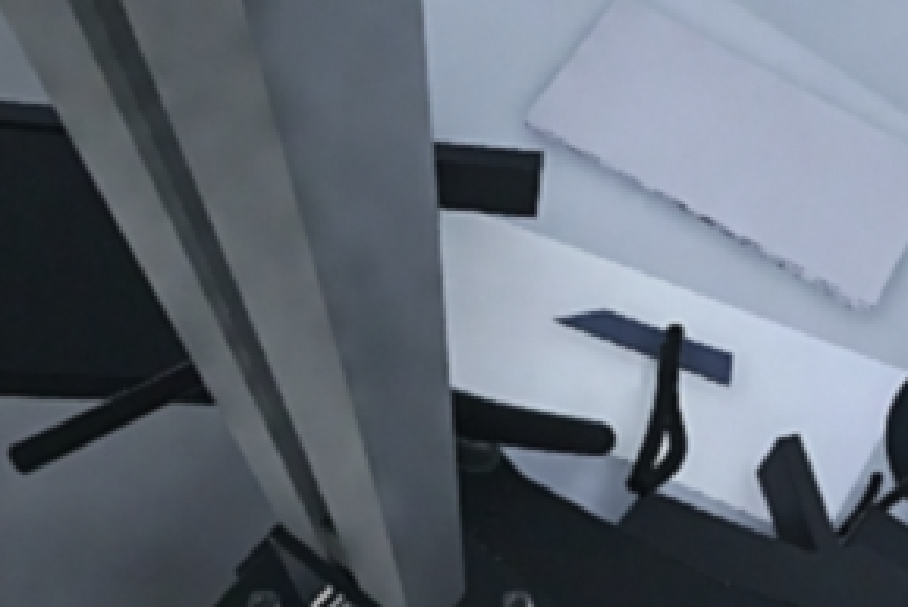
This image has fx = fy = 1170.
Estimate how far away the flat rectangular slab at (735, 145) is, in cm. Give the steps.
Actual span ~ 14.7 cm
Endpoints: (575, 56), (907, 241)
Span in the image = sqrt((907 - 575)**2 + (241 - 56)**2) = 380 px
Depth = focal length * actual span / span in the image = 1170 * 14.7 / 380 = 45.3 cm
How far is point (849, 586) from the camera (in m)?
0.35
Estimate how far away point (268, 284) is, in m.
0.12
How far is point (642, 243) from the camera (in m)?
0.43
